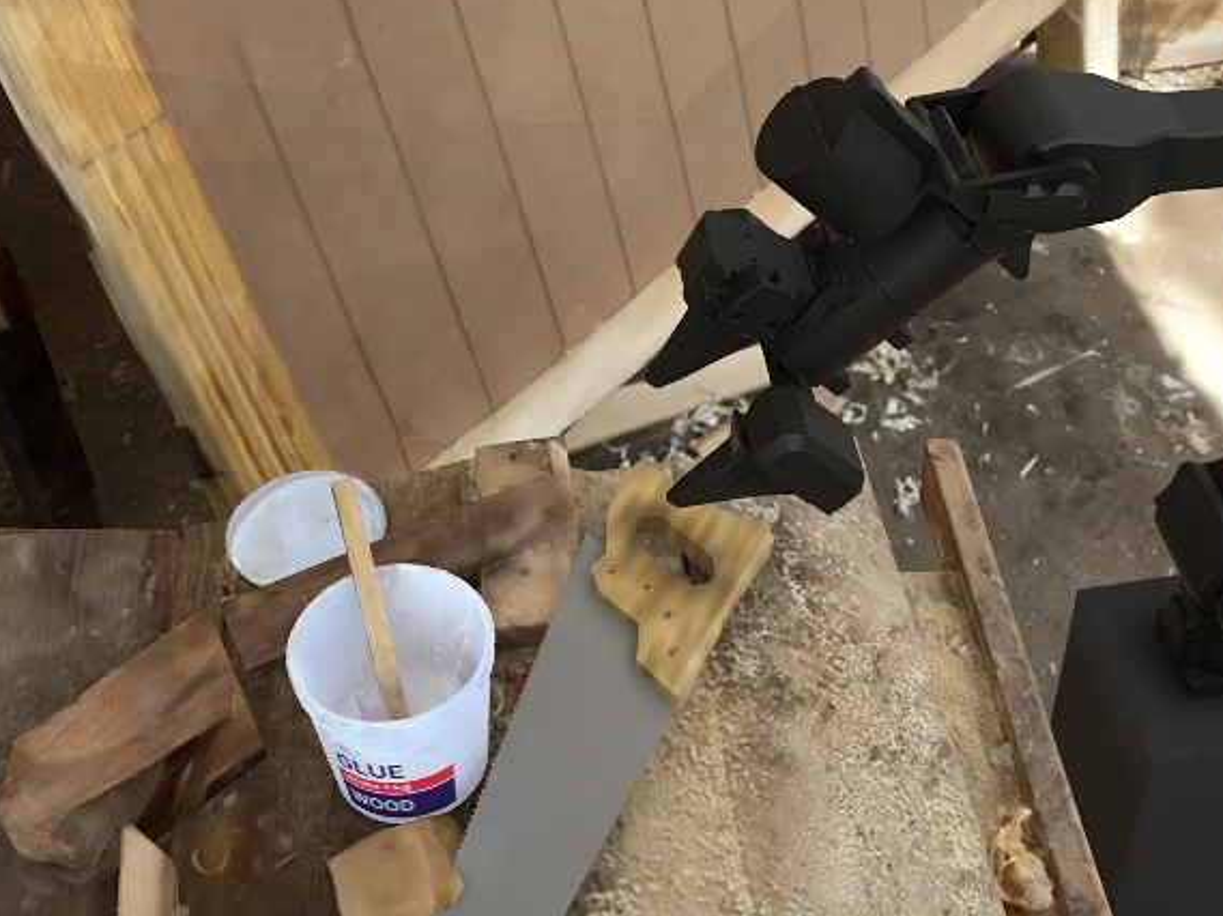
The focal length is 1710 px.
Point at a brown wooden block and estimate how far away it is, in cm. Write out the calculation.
Location: (136, 775)
Edges: (84, 690), (177, 823)
Apparent span = √((177 - 84)² + (823 - 690)²) = 162 px
Actual span ≈ 10.1 cm
Distance = focal length · actual span / apparent span = 1710 · 10.1 / 162 = 106.6 cm
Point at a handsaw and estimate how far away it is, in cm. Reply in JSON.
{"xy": [574, 699], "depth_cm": 107.9}
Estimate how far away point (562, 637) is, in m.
1.11
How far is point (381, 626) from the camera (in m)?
1.05
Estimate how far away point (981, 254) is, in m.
0.83
